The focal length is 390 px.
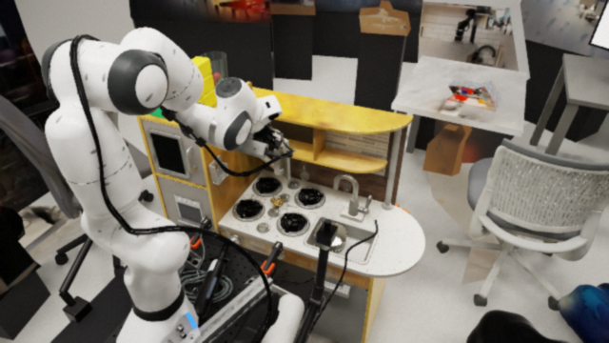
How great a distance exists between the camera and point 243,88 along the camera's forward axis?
97.4 centimetres

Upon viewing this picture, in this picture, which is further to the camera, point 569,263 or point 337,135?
point 569,263

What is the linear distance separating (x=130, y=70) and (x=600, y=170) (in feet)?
4.883

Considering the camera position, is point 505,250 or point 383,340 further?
point 505,250

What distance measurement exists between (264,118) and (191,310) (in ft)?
1.746

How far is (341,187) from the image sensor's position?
1705 millimetres

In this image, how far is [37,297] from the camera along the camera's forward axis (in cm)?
191.1

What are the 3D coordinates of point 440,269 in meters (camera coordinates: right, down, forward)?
(0.716, 0.515, 2.074)

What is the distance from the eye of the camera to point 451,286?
198.9 cm

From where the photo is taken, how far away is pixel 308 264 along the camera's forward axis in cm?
147.9

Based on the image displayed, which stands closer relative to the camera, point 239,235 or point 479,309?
point 239,235

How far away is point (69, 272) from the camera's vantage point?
1093 millimetres

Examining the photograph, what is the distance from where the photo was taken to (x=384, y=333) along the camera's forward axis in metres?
1.794

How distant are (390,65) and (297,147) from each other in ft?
5.507

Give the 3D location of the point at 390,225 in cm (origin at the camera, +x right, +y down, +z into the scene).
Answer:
(34.0, 21.2, 155.3)

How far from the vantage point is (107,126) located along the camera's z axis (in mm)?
631

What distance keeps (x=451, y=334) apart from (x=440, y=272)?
346 millimetres
